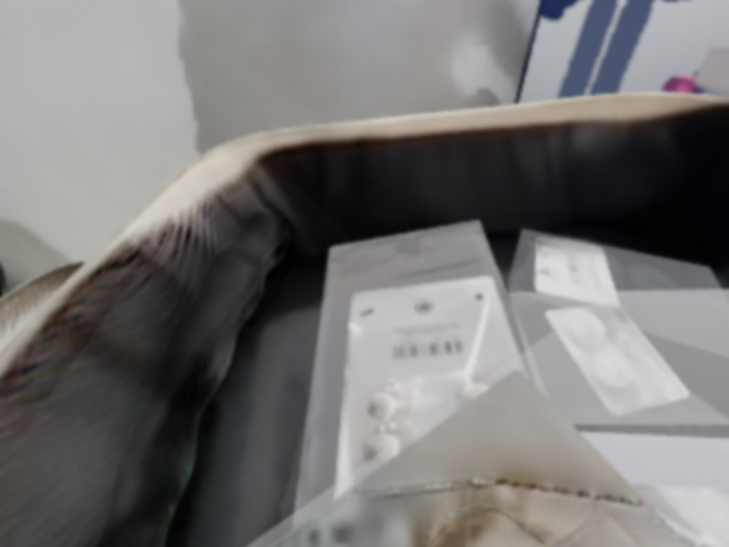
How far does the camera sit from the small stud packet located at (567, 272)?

0.144m

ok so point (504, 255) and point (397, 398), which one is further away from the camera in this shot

Point (504, 255)

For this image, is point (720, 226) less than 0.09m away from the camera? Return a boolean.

False

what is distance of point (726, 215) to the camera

0.134m

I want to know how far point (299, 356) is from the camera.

0.127m

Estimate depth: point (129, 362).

0.091m

